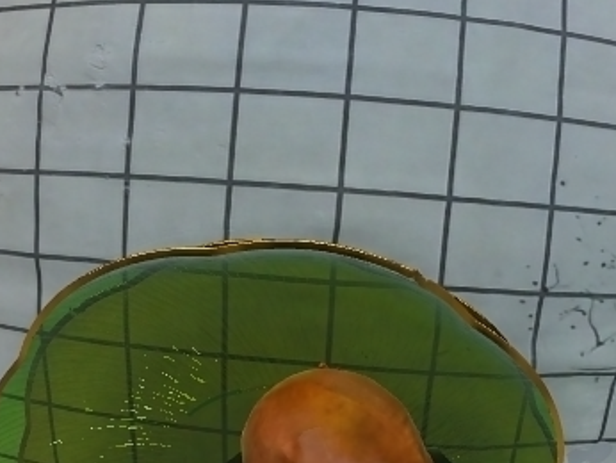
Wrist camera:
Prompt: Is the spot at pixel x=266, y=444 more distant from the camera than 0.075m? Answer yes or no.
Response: Yes.

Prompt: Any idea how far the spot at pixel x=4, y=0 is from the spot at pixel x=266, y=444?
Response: Approx. 0.236m.

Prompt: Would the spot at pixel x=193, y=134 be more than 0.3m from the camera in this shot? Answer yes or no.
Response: No.

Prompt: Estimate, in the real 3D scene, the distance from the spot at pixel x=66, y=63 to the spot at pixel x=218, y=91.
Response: Approx. 0.075m.

